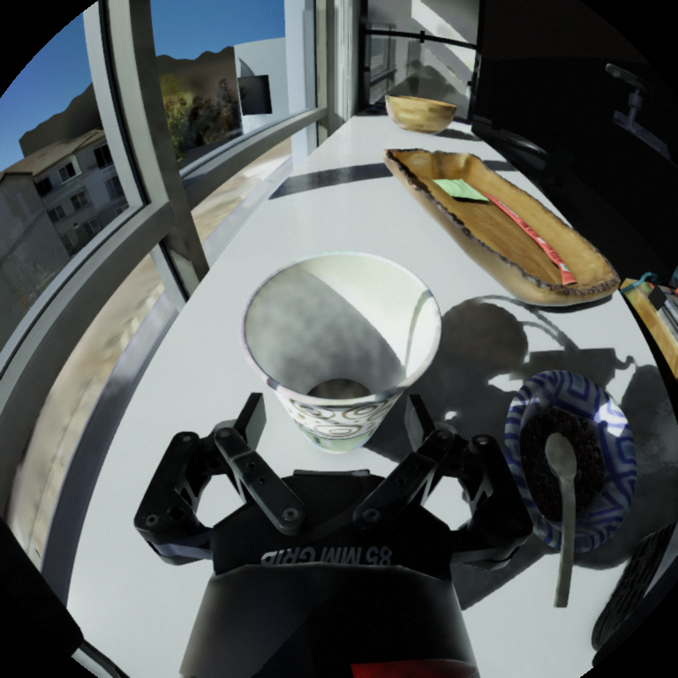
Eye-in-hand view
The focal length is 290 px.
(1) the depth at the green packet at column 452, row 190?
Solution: 0.419 m.
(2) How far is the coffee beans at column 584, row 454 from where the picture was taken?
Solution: 0.166 m.
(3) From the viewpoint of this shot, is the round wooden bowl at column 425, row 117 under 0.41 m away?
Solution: Nope.
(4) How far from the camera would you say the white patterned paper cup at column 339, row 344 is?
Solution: 0.199 m.
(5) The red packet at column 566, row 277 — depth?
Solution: 0.292 m.
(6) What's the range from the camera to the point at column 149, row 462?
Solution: 0.181 m.
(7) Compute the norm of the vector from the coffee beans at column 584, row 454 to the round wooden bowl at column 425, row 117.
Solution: 1.146 m.
